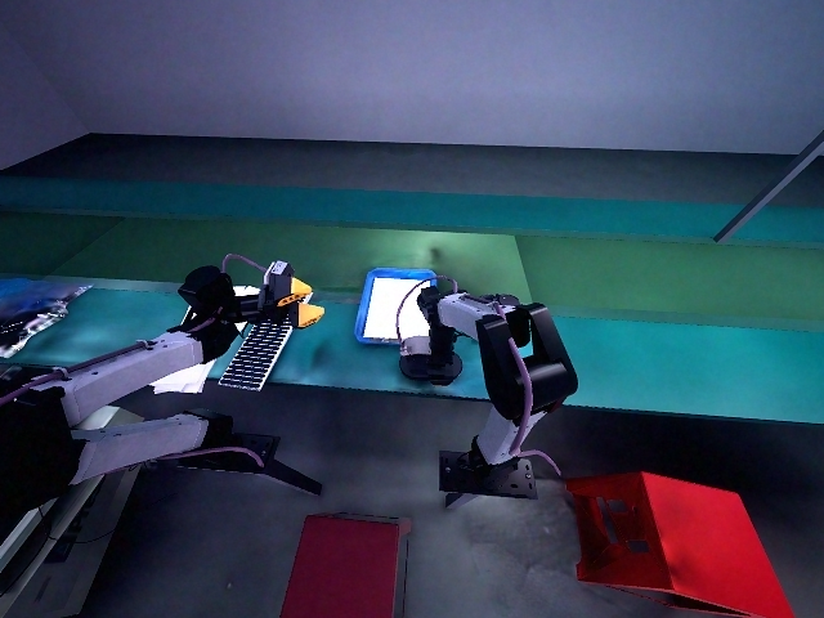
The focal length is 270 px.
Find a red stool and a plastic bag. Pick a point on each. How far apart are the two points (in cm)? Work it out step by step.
Red stool: at (349, 549), depth: about 74.2 cm
Plastic bag: at (37, 298), depth: about 91.7 cm
Offset in the image plane: about 130.1 cm
Depth offset = 91.7 - 74.2 = 17.5 cm
Distance = sqrt(offset in the image plane^2 + depth offset^2) = sqrt(130.1^2 + 17.5^2) = 131.3 cm
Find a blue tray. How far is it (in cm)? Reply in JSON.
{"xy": [362, 322], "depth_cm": 86.9}
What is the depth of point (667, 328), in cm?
86.4
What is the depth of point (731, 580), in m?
0.705
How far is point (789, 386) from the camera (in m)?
0.740
